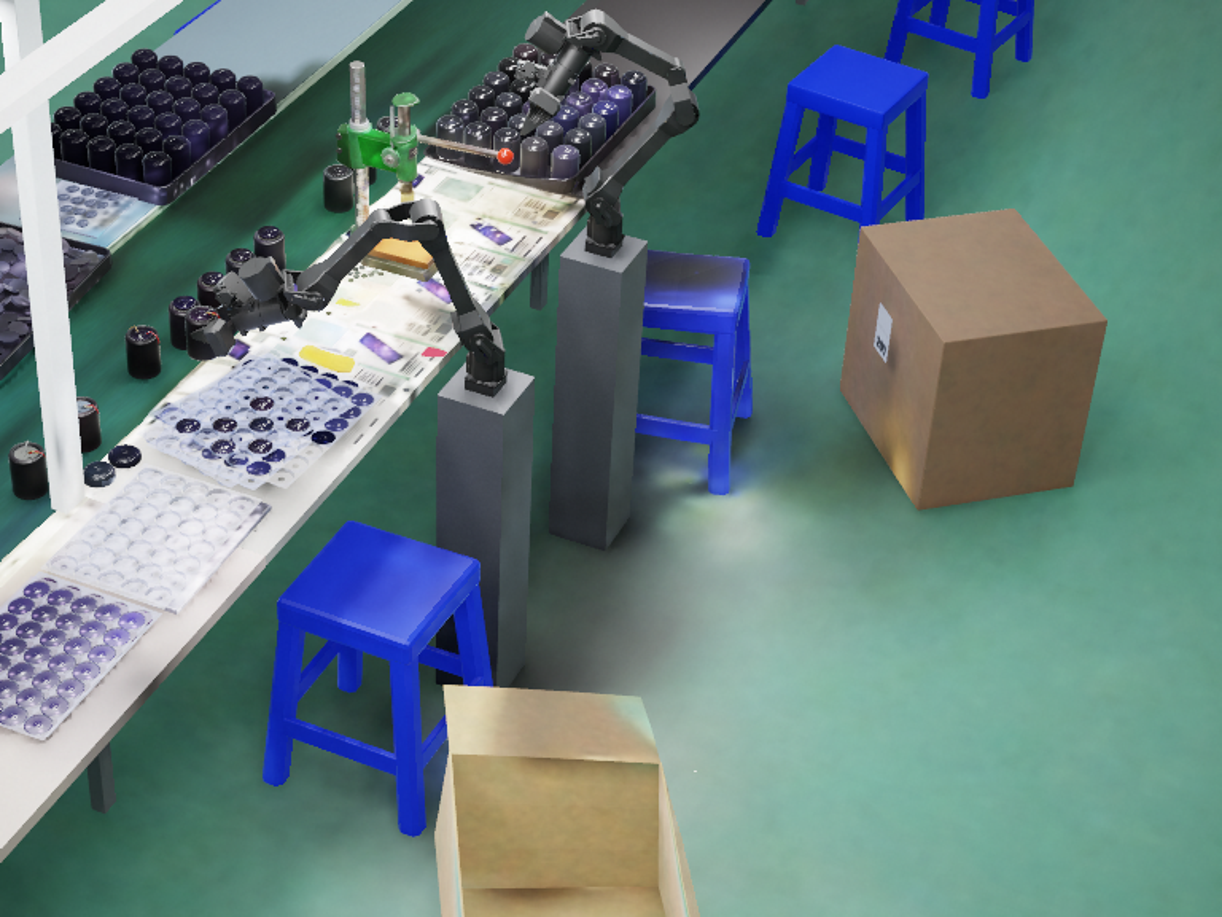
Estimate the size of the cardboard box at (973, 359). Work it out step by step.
True size ≈ 68.2 cm
Edge pixels: (956, 215), (991, 499)
Size in the image = √((991 - 956)² + (499 - 215)²) = 286 px
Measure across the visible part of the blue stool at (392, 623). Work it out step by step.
True size ≈ 43.4 cm
Edge pixels: (343, 755), (422, 543)
Size in the image = √((422 - 343)² + (755 - 543)²) = 226 px
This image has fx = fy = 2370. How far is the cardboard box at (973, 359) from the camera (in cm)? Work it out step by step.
Depth = focal length · true size / size in the image = 2370 · 68.2 / 286 = 565.2 cm
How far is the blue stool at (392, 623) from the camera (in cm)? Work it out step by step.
Depth = focal length · true size / size in the image = 2370 · 43.4 / 226 = 455.1 cm
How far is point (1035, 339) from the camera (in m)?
5.272
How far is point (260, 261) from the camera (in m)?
4.285
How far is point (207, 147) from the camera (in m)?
5.105
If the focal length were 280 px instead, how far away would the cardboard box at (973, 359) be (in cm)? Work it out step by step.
Depth = focal length · true size / size in the image = 280 · 68.2 / 286 = 66.8 cm
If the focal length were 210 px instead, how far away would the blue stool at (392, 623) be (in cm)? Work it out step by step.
Depth = focal length · true size / size in the image = 210 · 43.4 / 226 = 40.3 cm
